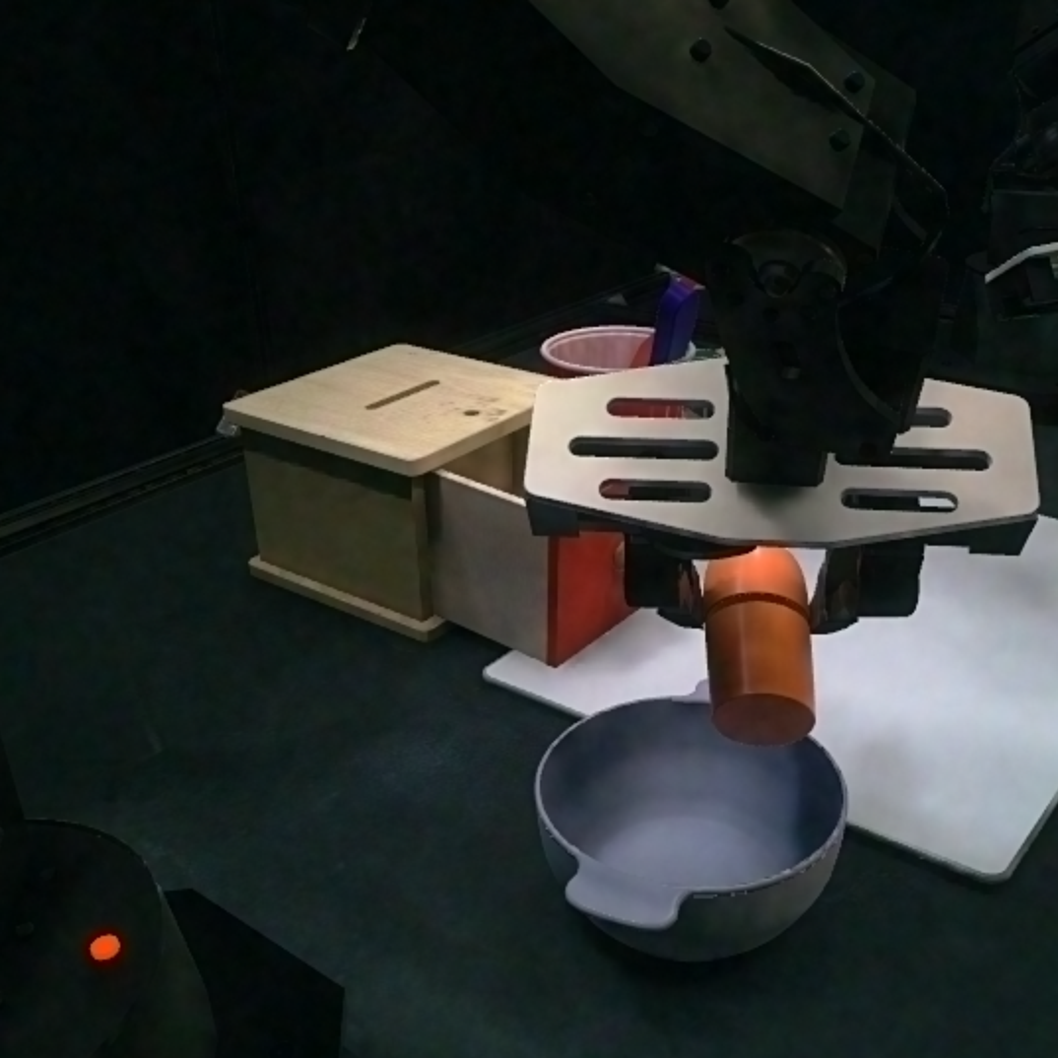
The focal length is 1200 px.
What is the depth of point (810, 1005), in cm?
42.9
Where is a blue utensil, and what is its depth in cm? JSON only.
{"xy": [664, 351], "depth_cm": 73.5}
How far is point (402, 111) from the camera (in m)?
0.985
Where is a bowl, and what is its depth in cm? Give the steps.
Pixel: (629, 828)
Edge pixels: (548, 748), (819, 894)
Size in the image = √((819 − 548)² + (894 − 748)²) = 308 px
True size ≈ 12.1 cm
Depth = focal length × true size / size in the image = 1200 × 12.1 / 308 = 47.1 cm
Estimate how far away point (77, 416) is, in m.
0.818
